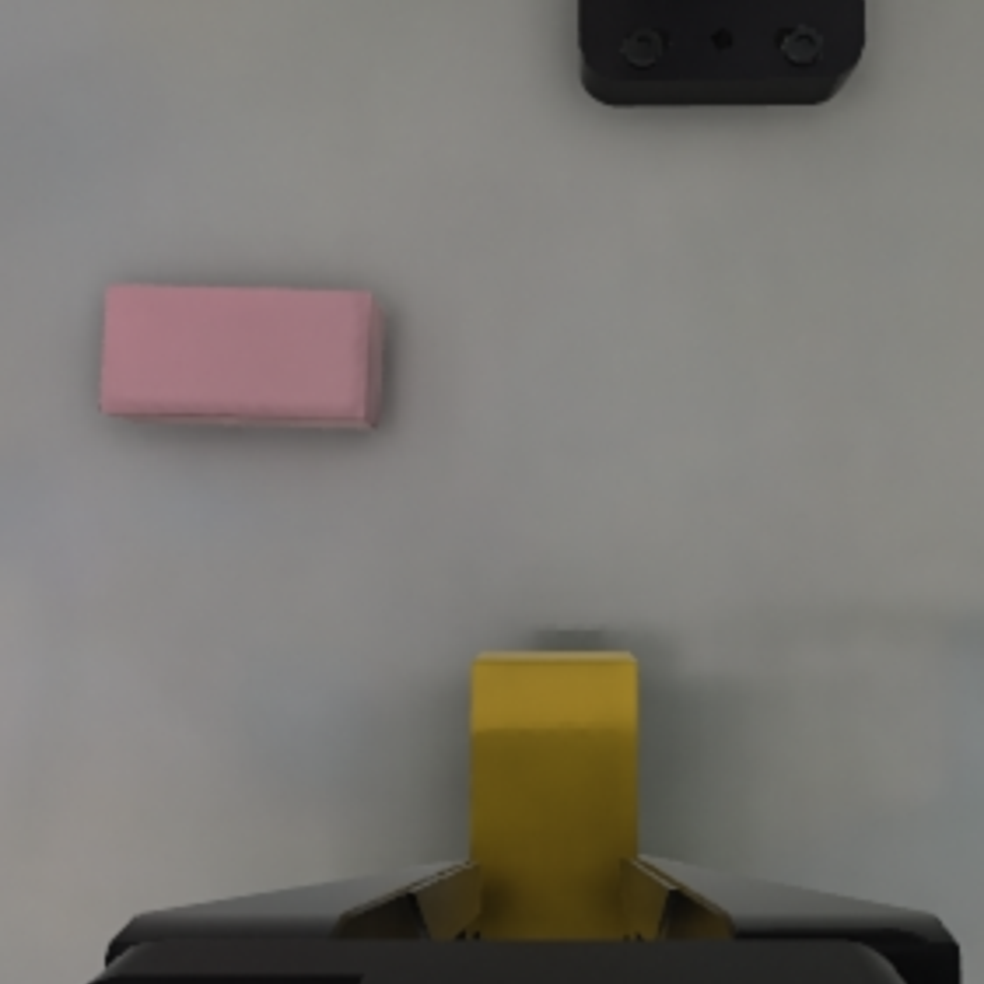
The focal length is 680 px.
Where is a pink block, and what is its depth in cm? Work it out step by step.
Location: (316, 365)
Opposite edges: (102, 352), (381, 360)
Span in the image = √((381 − 102)² + (360 − 352)²) = 279 px
Physical span ≈ 6.5 cm
Depth = focal length × physical span ÷ span in the image = 680 × 6.5 ÷ 279 = 15.8 cm
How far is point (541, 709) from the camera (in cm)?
12.5
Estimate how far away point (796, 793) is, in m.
0.17
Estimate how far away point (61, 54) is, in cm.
17.6
